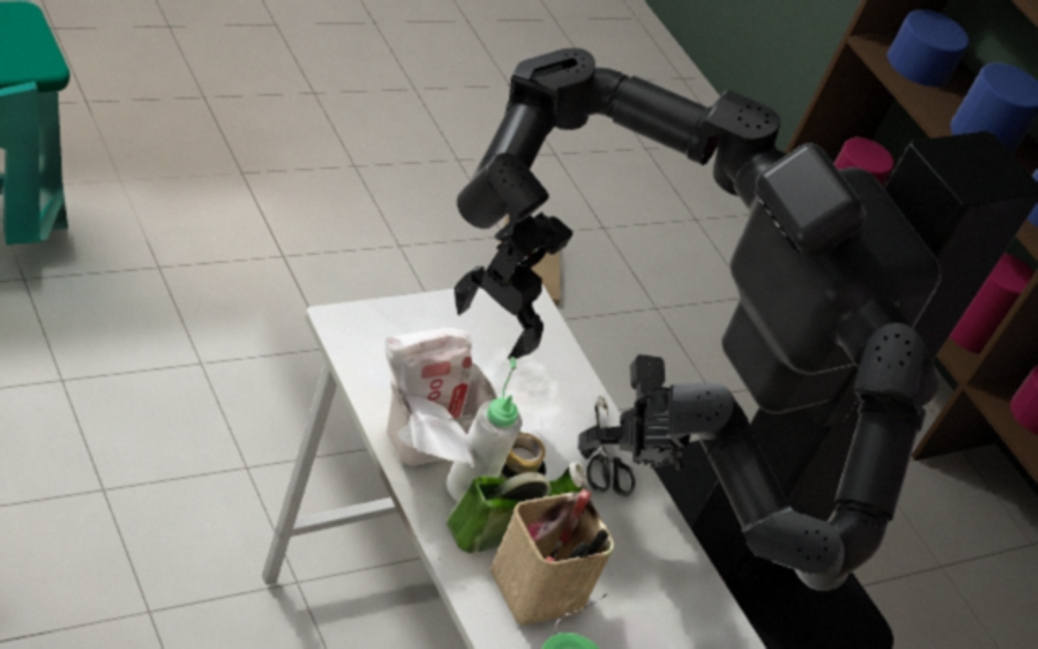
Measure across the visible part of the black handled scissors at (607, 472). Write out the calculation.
Physical size ≈ 9.2 cm
Endpoints: (593, 457), (629, 496)
Size in pixels = sqrt((629 - 593)^2 + (496 - 457)^2) = 53 px
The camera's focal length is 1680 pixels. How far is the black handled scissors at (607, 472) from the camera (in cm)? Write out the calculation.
Depth = focal length * physical size / size in pixels = 1680 * 9.2 / 53 = 291.6 cm
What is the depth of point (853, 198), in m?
2.401
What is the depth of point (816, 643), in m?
3.183
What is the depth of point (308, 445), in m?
3.027
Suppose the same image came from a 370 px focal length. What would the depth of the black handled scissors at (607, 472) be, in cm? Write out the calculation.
Depth = focal length * physical size / size in pixels = 370 * 9.2 / 53 = 64.2 cm
